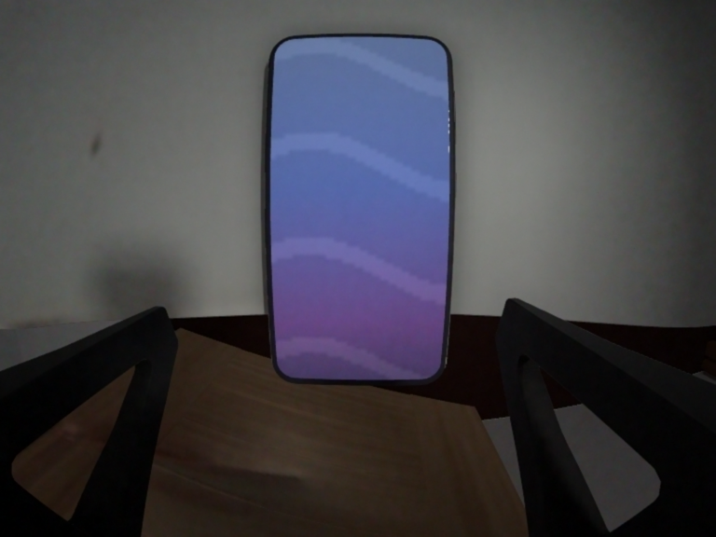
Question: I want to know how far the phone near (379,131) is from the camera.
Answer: 11.9 centimeters

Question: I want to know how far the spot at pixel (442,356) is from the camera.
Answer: 13.3 centimeters

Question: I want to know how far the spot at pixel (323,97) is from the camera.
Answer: 11.6 centimeters

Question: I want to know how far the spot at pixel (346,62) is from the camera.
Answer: 11.4 centimeters

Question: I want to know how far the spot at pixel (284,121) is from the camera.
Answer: 11.8 centimeters

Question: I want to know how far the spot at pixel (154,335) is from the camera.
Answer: 7.8 centimeters

